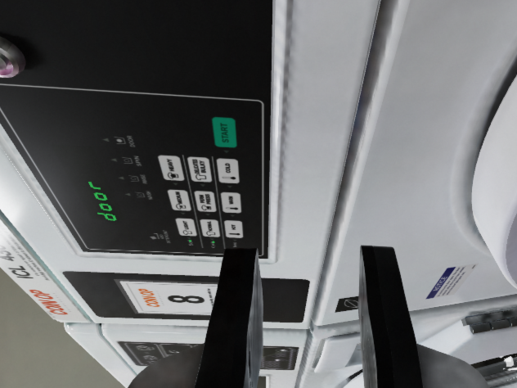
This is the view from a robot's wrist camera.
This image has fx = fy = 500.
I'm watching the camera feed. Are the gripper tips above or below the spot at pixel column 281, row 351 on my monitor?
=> In the image, the gripper tips are above the spot at pixel column 281, row 351.
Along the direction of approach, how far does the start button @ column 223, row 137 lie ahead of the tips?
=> Still 14.0 cm.
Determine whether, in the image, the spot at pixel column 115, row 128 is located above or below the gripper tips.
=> The spot at pixel column 115, row 128 appears above the gripper tips in the image.
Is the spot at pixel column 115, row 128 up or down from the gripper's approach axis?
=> In gripper coordinates, the vertical direction toward the spot at pixel column 115, row 128 is down.
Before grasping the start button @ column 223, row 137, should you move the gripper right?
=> Nope.
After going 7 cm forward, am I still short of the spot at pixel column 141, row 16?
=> Yep.
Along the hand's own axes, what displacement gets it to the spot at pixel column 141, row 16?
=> It's 6.9 cm left, 2.7 cm up and 11.2 cm forward.
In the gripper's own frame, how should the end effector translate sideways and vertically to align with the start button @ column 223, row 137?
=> Go 4.9 cm left and 4.2 cm down.
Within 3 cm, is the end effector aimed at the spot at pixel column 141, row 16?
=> Nope.
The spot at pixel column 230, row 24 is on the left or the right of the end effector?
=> Left, that's it.
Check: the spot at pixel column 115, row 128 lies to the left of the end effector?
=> Yep.
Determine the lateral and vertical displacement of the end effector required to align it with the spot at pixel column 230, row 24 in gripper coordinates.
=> To line the gripper up with the spot at pixel column 230, row 24 in its own frame, it should move 3.5 cm left and 2.4 cm up.
